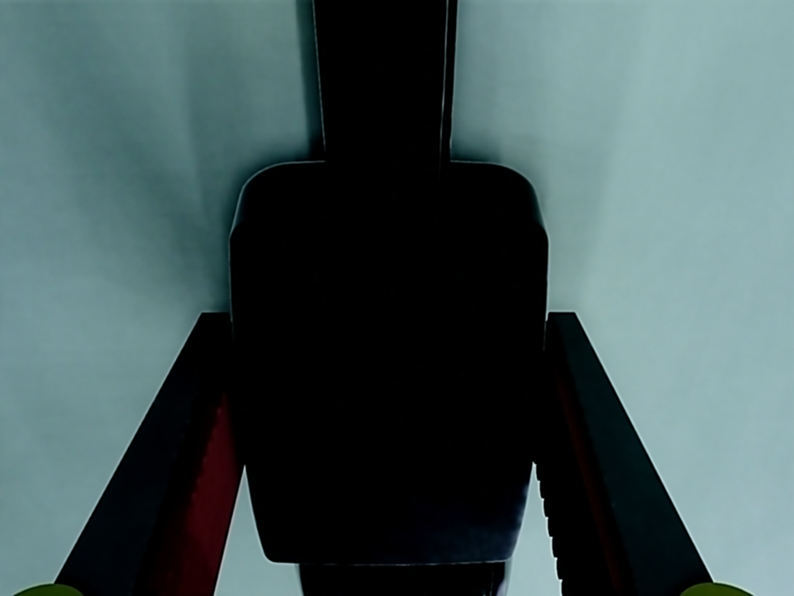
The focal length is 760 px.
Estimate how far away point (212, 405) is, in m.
0.11
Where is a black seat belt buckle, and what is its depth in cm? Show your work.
Pixel: (426, 429)
Edges: (230, 282), (547, 282)
Span in pixels = 547 - 230 = 317 px
Physical span ≈ 4.5 cm
Distance from the camera = focal length · physical span / span in pixels = 760 · 4.5 / 317 = 10.8 cm
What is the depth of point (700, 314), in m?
0.16
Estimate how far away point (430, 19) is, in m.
0.10
